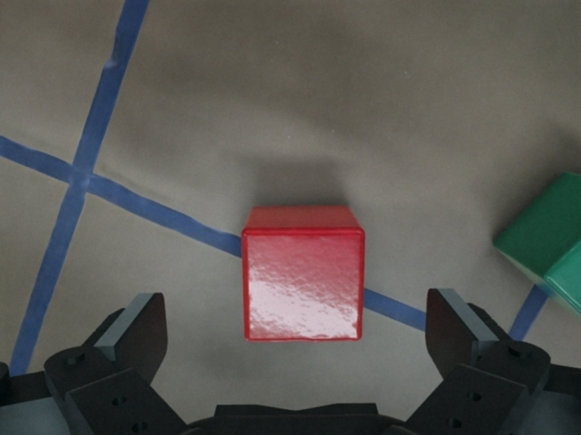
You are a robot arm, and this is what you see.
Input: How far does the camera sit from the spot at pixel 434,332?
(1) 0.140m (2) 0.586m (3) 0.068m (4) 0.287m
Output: 1
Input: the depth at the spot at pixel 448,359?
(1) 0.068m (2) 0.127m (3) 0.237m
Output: 2
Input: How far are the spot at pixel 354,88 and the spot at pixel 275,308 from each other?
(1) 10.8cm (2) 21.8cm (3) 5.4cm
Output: 1
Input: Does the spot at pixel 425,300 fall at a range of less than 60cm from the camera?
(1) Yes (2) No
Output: 1
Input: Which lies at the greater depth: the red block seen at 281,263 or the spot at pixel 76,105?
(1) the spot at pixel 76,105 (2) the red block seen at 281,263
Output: 1
